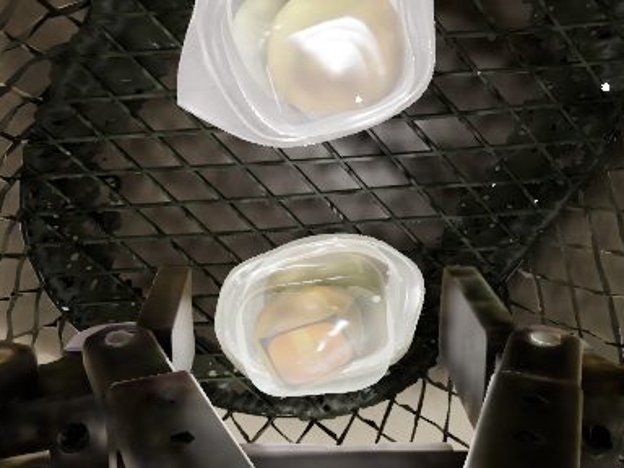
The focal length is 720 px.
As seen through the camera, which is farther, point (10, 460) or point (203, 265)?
point (203, 265)

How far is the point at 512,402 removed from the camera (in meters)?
0.093

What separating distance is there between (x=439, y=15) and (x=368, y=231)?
5.2cm

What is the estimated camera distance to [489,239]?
0.175m

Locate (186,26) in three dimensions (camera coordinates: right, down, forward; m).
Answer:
(-0.026, -0.042, 0.146)

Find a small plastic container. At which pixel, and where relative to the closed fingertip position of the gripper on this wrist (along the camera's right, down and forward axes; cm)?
[270, 299], offset (-0.9, -0.3, -2.4)

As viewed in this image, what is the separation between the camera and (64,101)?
0.492 feet

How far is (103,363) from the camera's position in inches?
4.27

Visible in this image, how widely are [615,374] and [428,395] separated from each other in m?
0.083

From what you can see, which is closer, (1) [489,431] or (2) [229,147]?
(1) [489,431]

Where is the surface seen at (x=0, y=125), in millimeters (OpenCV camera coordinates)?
(-62, -22, 141)

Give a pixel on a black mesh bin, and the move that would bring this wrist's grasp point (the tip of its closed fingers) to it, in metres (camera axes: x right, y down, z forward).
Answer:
(96, 77), offset (-0.045, -0.049, -0.021)

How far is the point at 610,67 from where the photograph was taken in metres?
0.156

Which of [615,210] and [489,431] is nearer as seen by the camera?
[489,431]

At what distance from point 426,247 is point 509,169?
26mm

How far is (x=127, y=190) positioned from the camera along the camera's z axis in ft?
0.543

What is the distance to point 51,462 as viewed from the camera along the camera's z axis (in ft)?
0.373

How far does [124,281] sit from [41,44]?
2.27 inches

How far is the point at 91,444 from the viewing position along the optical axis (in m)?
0.115
